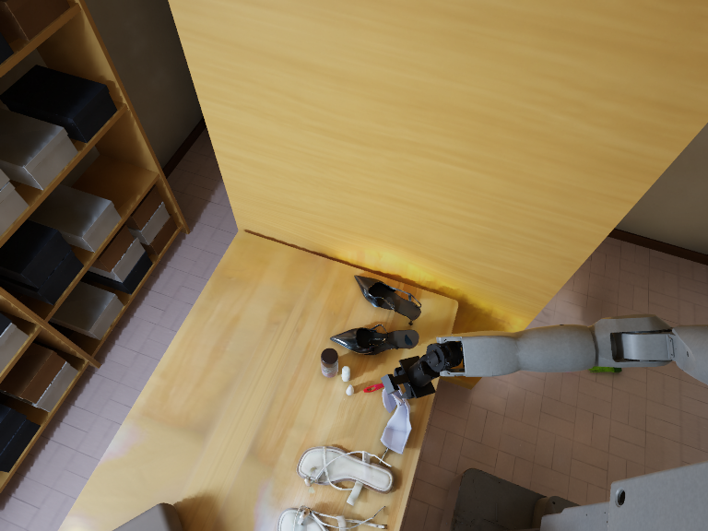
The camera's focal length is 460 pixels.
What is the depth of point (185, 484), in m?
1.21
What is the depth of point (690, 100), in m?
0.77
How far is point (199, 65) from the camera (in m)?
1.08
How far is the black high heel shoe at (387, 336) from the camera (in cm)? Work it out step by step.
Physical size ≈ 23.7 cm
Edges: (340, 345), (417, 332)
Size in the image = sqrt((417 - 340)^2 + (345 - 332)^2) = 78 px
Depth = focal length * physical size / size in the image = 460 * 23.7 / 78 = 139.8 cm
